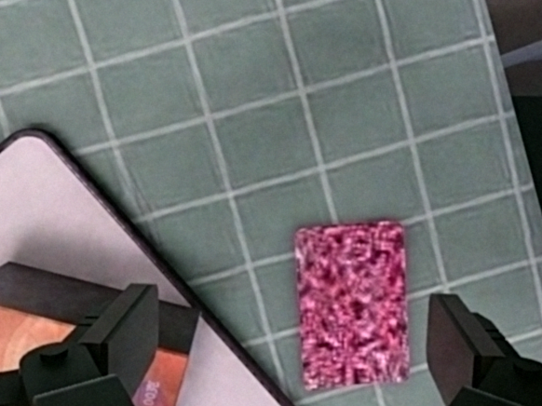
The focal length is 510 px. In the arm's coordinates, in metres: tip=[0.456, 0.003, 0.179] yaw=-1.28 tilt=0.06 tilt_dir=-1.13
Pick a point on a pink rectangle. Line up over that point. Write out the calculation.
Pink rectangle: at (361, 278)
Spot straight below the gripper: (283, 221)
Gap right in the picture ≈ 0.041 m
Gap up in the picture ≈ -0.029 m
Picture right, in the arm's axes = (cos(yaw), sin(yaw)) = (cos(-1.28), sin(-1.28)) = (0.287, -0.958)
Picture up, in the arm's axes = (-sin(yaw), cos(yaw)) = (0.958, 0.287)
Move = gap right · picture right + gap up · picture up = 0.041 · (0.287, -0.958) + (-0.029) · (0.958, 0.287) = (-0.016, -0.048) m
New position = tip + move = (0.456, 0.003) + (-0.016, -0.048) = (0.440, -0.045) m
Distance to move = √((-0.016)² + (-0.048)²) = 0.051 m
Lined up already (within 0.02 m)? 0.051 ≥ 0.02, so no
